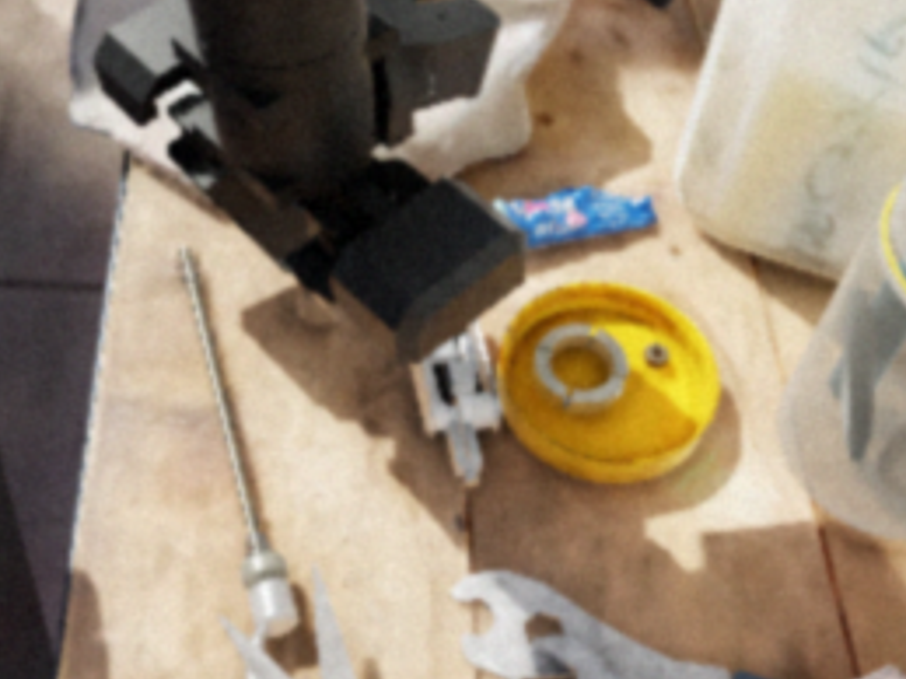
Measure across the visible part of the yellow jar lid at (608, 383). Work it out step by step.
Physical size ≈ 9.1 cm
Edges: (507, 332), (702, 430)
Size in the image = √((702 − 507)² + (430 − 332)²) = 218 px
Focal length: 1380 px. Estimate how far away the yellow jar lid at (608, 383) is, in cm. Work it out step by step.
Distance = focal length × physical size ÷ size in the image = 1380 × 9.1 ÷ 218 = 57.6 cm
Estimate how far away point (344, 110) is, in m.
0.47
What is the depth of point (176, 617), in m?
0.49
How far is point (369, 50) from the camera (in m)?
0.46
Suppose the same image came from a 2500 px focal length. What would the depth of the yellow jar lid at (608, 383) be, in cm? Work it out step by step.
Distance = focal length × physical size ÷ size in the image = 2500 × 9.1 ÷ 218 = 104.4 cm
